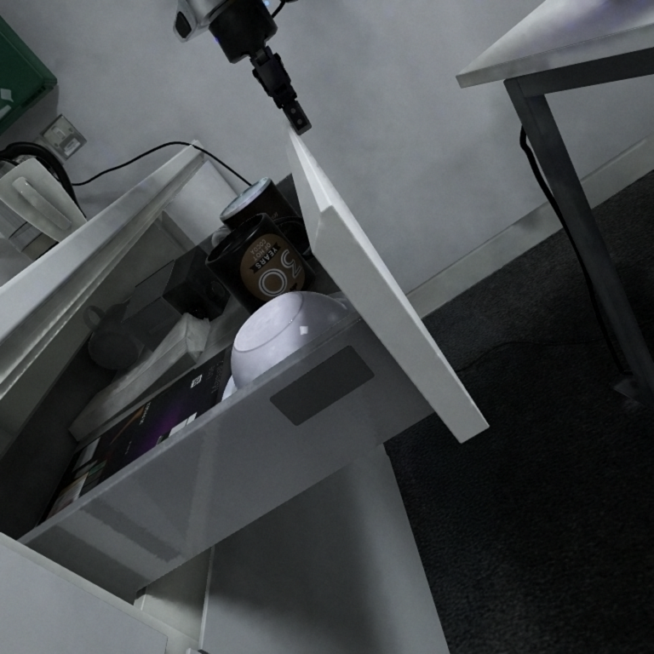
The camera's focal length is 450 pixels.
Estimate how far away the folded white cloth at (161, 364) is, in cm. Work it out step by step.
Actual size ≈ 23.1 cm
Opposite edges: (78, 441), (209, 321)
Apparent size = sqrt((209 - 78)^2 + (441 - 321)^2) = 178 px
Depth = focal length * actual size / apparent size = 450 * 23.1 / 178 = 58.4 cm
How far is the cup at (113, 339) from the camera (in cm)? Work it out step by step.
Actual size ≈ 10.5 cm
Opposite edges: (108, 307), (119, 369)
Apparent size = sqrt((119 - 108)^2 + (369 - 307)^2) = 63 px
Depth = focal length * actual size / apparent size = 450 * 10.5 / 63 = 75.0 cm
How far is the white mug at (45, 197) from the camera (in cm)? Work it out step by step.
Actual size ≈ 6.6 cm
Opposite edges: (24, 219), (59, 184)
Apparent size = sqrt((59 - 24)^2 + (219 - 184)^2) = 49 px
Depth = focal length * actual size / apparent size = 450 * 6.6 / 49 = 60.6 cm
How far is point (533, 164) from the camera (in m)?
0.647
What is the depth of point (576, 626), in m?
0.729
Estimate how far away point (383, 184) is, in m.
1.373
